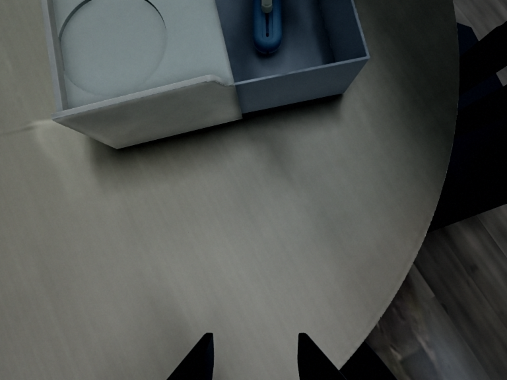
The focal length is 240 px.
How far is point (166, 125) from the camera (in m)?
0.239
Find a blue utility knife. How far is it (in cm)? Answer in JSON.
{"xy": [269, 30], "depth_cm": 25.1}
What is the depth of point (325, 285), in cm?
24.6
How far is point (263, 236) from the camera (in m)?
0.254
